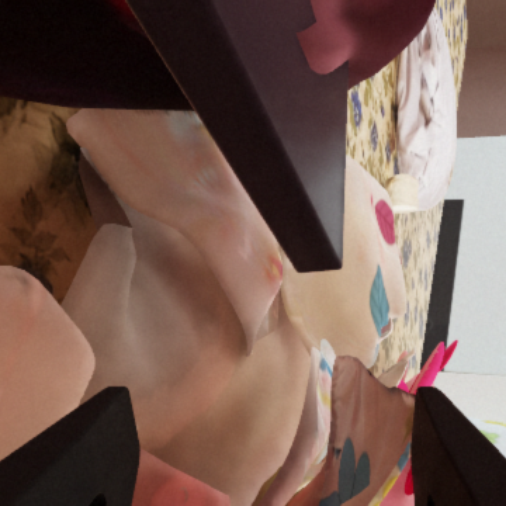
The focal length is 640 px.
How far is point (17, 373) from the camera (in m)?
0.124
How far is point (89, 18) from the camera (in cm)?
11.5
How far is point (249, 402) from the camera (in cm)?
26.4
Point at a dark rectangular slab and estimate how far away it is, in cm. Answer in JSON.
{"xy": [304, 153], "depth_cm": 13.3}
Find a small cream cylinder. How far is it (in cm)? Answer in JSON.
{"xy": [398, 189], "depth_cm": 57.0}
